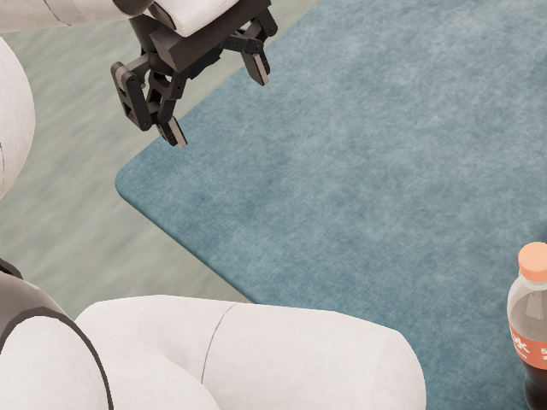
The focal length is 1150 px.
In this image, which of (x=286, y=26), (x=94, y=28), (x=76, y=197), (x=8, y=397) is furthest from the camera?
(x=94, y=28)

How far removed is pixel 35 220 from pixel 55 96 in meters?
0.373

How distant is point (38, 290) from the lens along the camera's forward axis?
0.464 meters

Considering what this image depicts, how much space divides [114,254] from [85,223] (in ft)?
0.396

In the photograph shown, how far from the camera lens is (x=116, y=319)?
0.760m

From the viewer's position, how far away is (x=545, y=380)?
101.3 centimetres

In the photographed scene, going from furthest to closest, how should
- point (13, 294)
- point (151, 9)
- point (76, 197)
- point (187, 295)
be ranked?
point (76, 197) > point (187, 295) > point (151, 9) > point (13, 294)

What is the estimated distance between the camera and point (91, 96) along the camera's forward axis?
8.731 ft

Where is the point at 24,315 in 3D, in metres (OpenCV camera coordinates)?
(-0.095, 0.042, 0.438)

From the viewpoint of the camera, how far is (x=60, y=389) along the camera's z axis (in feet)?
1.407

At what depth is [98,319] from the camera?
773 millimetres

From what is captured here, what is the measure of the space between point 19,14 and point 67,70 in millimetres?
2028

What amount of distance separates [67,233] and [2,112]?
189.4cm

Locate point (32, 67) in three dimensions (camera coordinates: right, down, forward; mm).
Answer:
(-582, -332, 2783)

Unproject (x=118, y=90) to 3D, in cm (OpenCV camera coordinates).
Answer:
(-12.7, -9.3, 93.9)

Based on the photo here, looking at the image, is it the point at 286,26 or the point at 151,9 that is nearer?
the point at 151,9

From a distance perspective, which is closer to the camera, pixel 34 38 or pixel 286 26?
pixel 286 26

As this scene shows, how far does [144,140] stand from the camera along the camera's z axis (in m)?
2.522

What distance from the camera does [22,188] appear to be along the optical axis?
99.54 inches

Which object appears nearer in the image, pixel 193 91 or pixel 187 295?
pixel 187 295

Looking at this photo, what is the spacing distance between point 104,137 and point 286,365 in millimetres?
1910

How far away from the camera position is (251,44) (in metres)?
0.974

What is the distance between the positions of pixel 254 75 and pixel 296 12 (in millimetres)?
1677
